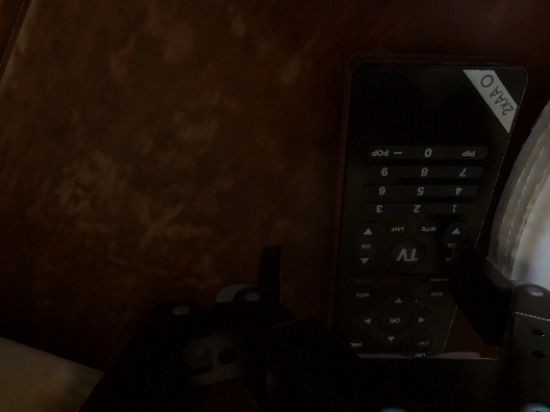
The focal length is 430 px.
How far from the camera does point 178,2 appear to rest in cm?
14.3

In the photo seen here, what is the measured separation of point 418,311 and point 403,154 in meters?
0.077

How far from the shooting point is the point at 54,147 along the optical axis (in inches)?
6.79

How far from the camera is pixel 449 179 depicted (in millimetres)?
144

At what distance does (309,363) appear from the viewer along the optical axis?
8.4 cm

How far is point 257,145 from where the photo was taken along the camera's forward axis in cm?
16.9

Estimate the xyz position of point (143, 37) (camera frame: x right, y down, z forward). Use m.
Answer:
(-0.043, -0.056, 0.150)

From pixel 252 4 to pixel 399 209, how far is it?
85 mm

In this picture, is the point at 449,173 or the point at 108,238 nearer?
the point at 449,173

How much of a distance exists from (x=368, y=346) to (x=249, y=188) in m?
0.091

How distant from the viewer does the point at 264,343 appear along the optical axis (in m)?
0.100

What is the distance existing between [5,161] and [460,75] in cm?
16.8

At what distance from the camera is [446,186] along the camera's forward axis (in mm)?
145

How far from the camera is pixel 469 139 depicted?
0.136 metres

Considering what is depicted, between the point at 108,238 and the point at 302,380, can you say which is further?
the point at 108,238

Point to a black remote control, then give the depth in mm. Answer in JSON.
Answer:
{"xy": [398, 231], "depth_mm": 156}

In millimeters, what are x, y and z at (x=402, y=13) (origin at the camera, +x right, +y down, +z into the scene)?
(43, -64, 141)

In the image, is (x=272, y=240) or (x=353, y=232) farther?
(x=272, y=240)
